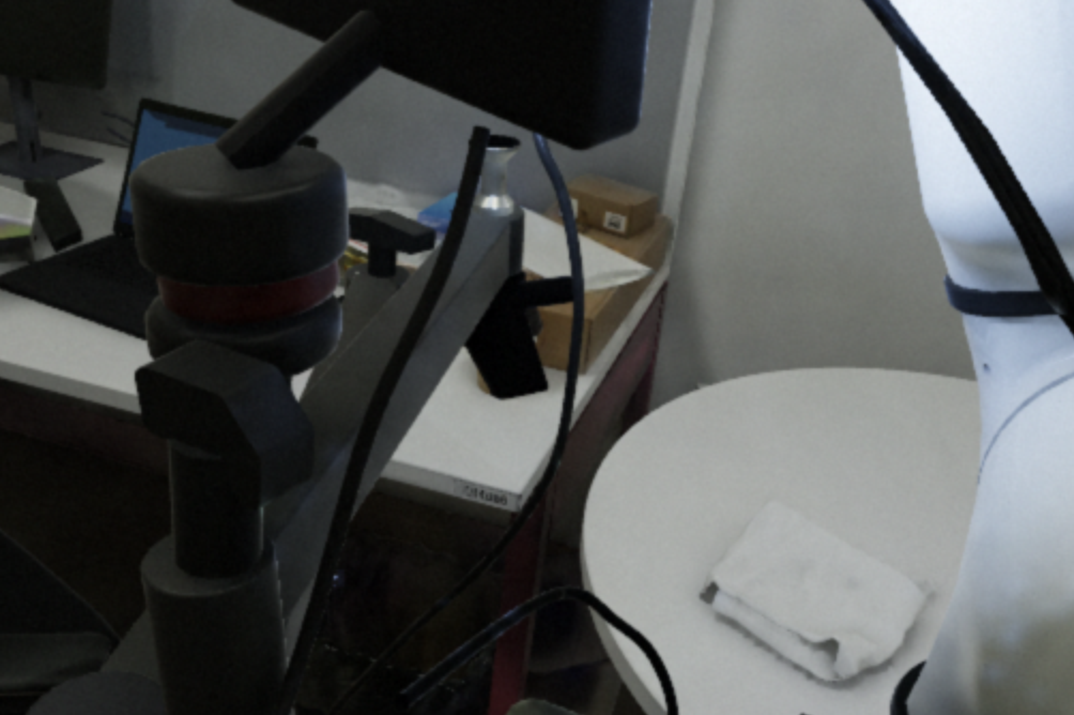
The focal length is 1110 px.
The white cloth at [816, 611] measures 7.0in across.
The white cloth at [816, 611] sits 40.3in from the camera.
